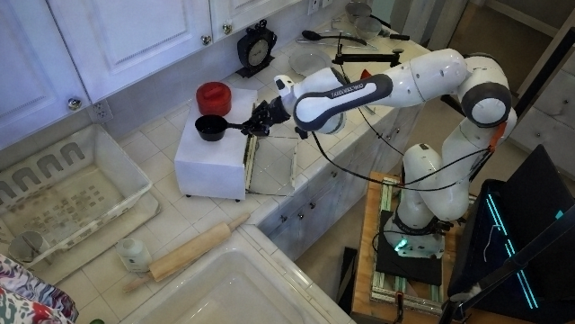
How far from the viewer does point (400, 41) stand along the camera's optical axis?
205.9 cm

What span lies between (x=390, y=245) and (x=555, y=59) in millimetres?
752

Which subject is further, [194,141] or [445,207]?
[194,141]

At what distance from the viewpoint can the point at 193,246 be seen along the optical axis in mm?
1234

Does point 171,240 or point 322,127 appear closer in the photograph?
point 322,127

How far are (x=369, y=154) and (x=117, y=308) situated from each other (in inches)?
51.03

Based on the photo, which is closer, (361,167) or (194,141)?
(194,141)

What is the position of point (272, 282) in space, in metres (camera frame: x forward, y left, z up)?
(1.247, 0.046, -0.375)

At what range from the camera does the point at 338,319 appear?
1.184m

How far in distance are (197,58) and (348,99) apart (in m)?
0.842

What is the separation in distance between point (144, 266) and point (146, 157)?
0.454 metres

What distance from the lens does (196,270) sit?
1246mm

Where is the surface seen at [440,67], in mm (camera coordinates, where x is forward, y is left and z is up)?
(913, -351, 217)

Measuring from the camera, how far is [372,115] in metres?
1.716

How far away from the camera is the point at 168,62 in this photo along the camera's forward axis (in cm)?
108.4

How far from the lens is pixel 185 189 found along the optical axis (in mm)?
1356

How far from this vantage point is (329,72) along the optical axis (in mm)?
1075
